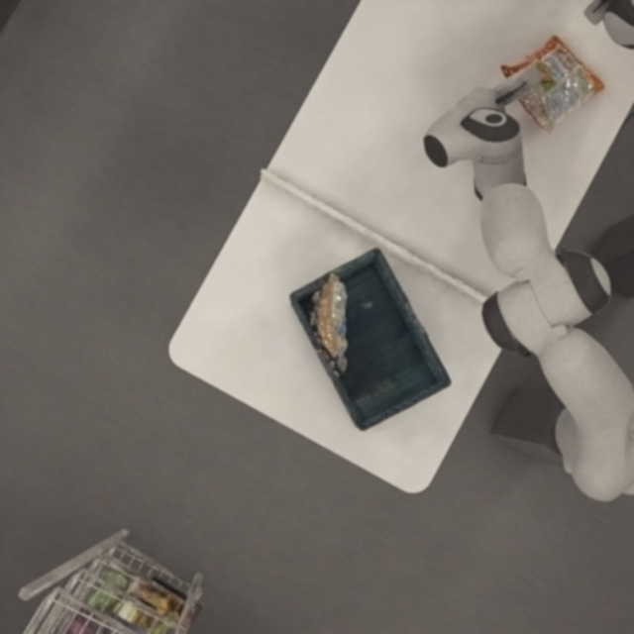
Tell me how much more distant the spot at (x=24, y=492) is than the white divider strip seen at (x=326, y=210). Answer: 73 centimetres
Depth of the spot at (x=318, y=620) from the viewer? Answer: 321 centimetres
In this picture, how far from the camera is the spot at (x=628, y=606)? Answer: 322 centimetres
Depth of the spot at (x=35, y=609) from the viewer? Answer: 321 centimetres
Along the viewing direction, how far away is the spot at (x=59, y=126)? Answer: 330 centimetres
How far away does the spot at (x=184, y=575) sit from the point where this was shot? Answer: 322 centimetres
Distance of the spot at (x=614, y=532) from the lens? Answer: 324 centimetres
